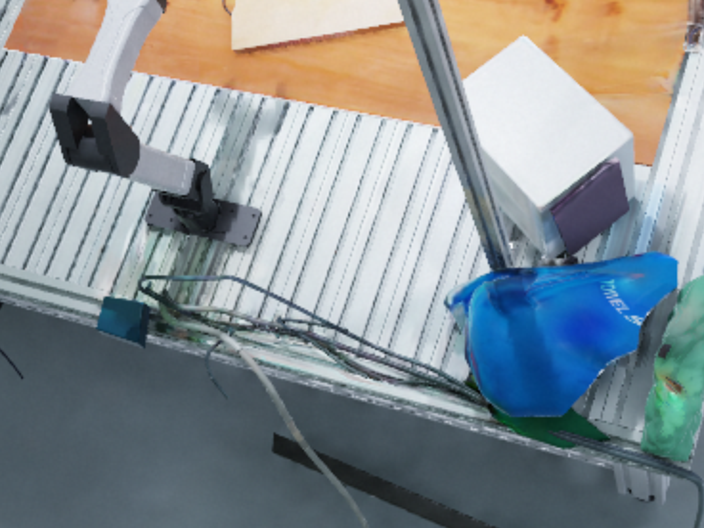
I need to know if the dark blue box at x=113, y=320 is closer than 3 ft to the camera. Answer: No.
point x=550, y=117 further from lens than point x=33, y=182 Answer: No.
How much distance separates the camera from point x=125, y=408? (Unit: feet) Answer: 9.2
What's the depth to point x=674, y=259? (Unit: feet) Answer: 5.9
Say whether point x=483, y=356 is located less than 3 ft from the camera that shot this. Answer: No.
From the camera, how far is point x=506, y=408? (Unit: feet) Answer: 5.8
